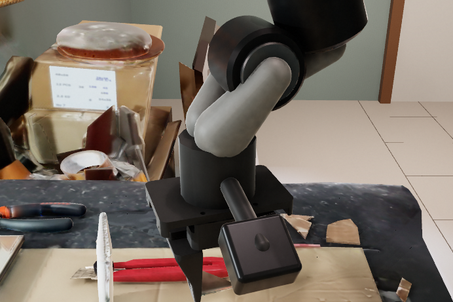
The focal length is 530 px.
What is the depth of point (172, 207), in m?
0.385
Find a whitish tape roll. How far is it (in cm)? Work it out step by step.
Location: (83, 158)
Edges: (64, 174), (104, 153)
Size in the image = sqrt((104 - 64)^2 + (174 - 153)^2) = 45 px
Real size: about 7.8 cm
Distance = focal length * real size / size in the image = 530 * 7.8 / 45 = 91.9 cm
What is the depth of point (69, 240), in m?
0.644
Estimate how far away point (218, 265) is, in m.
0.575
